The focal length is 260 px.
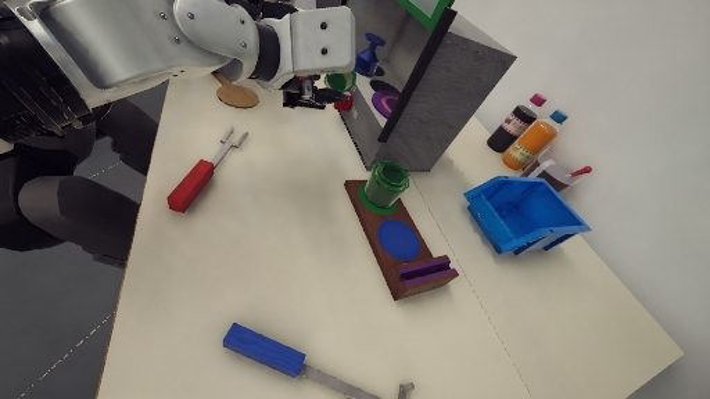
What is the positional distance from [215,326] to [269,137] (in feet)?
0.95

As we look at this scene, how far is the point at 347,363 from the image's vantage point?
0.26 meters

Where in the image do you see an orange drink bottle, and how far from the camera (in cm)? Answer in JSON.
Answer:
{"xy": [547, 133], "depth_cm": 60.0}

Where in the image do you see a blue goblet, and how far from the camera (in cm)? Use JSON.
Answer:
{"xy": [365, 67], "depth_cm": 51.4}

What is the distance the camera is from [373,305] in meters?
0.31

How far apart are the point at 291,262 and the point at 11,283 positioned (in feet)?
3.44

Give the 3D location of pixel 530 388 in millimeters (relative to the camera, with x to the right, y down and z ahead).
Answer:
(207, 223, 311)

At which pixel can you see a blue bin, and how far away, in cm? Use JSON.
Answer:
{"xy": [508, 212], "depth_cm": 53.8}

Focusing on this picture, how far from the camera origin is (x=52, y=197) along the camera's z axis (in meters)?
0.34

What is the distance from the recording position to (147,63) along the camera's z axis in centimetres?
16.6

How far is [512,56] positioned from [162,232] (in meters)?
0.49

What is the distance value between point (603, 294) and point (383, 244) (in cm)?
44.5

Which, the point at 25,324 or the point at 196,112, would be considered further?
the point at 25,324

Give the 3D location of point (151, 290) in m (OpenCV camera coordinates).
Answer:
(-0.186, 0.083, 0.242)

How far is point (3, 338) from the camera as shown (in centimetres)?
69.5

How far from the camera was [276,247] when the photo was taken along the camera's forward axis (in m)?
0.31

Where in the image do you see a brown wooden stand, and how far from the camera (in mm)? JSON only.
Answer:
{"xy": [395, 237], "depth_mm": 372}

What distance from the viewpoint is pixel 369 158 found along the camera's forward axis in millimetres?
455

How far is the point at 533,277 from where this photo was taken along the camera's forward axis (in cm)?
44.0

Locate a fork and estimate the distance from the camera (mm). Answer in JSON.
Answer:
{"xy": [179, 193], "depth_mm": 291}

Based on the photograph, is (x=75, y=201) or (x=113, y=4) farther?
(x=75, y=201)

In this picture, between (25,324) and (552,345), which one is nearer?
(552,345)
